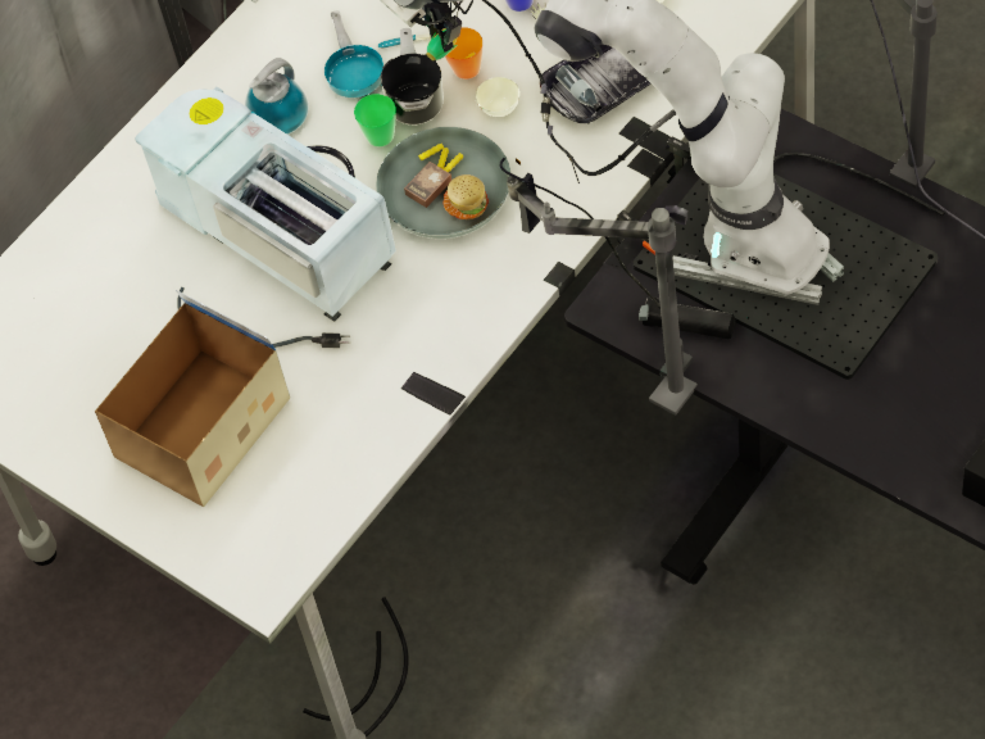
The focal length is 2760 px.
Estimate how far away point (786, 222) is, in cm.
479.6
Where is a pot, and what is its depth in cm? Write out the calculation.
Pixel: (407, 71)
Opposite edges: (383, 89), (437, 64)
Size in the image = sqrt((437 - 383)**2 + (89 - 64)**2) = 60 px
True size ~ 11.5 cm
Distance from the camera = focal length * true size / size in the image = 2760 * 11.5 / 60 = 529.0 cm
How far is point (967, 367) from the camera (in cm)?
476.2
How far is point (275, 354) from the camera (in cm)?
476.0
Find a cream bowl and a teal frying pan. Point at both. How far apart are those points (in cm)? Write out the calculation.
Cream bowl: pixel (507, 98), depth ~ 519.4 cm
Teal frying pan: pixel (352, 78), depth ~ 525.5 cm
Offset across the image ~ 29.9 cm
Depth offset = 525.5 - 519.4 = 6.1 cm
Total distance = sqrt(offset across the image**2 + depth offset**2) = sqrt(29.9**2 + 6.1**2) = 30.5 cm
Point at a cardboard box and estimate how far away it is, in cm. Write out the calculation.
Pixel: (200, 417)
Opposite edges: (145, 474), (245, 326)
Size in the image = sqrt((245 - 145)**2 + (474 - 326)**2) = 179 px
True size ~ 31.7 cm
Distance from the camera = focal length * true size / size in the image = 2760 * 31.7 / 179 = 488.8 cm
